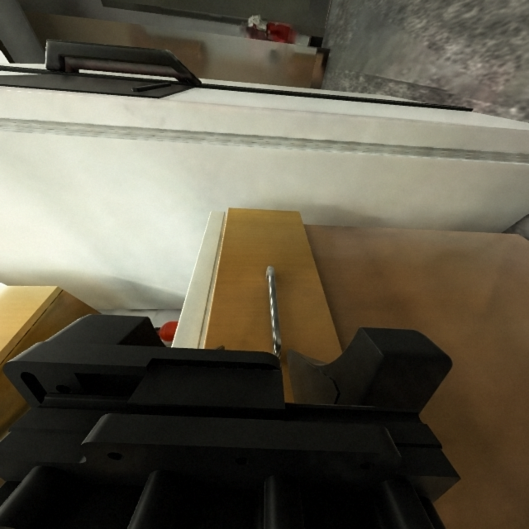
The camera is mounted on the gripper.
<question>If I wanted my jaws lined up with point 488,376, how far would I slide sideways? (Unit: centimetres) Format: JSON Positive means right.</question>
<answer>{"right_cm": 28.6}</answer>
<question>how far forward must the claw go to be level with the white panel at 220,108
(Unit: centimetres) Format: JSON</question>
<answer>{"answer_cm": 25.3}</answer>
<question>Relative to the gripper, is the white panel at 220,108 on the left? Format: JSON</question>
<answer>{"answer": true}</answer>
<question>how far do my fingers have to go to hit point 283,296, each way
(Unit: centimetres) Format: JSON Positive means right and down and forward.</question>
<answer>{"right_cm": 3.1, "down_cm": -0.7, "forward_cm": 7.8}</answer>
